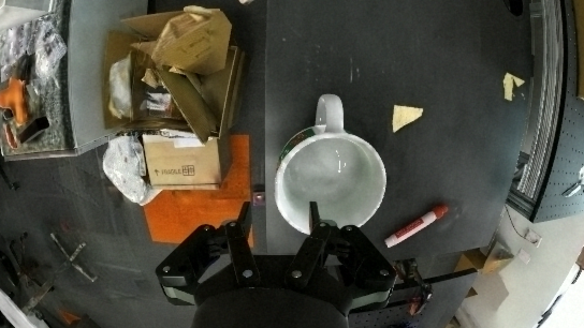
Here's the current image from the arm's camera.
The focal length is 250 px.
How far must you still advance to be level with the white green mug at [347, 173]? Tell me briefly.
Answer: The white green mug at [347, 173]: 11.4cm.
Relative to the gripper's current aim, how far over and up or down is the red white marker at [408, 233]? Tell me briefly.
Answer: Shift 20.3cm right and 11.0cm down.
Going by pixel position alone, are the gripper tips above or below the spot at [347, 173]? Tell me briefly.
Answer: The gripper tips appear below the spot at [347, 173] in the photo.
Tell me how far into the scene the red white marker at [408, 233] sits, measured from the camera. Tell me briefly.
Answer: Estimated at 36.7cm.
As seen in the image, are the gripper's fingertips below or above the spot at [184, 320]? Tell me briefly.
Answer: In the image, the gripper's fingertips are above the spot at [184, 320].
